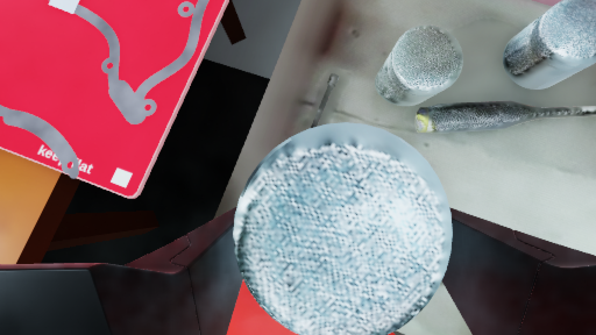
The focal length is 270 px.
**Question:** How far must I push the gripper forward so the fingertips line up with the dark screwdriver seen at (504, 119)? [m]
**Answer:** 0.150 metres

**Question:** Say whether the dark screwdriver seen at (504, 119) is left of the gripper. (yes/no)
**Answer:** No

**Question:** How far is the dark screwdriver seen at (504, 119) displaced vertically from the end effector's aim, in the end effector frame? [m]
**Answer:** 0.015 metres up

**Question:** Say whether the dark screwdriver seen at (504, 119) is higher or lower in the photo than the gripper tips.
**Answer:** Higher

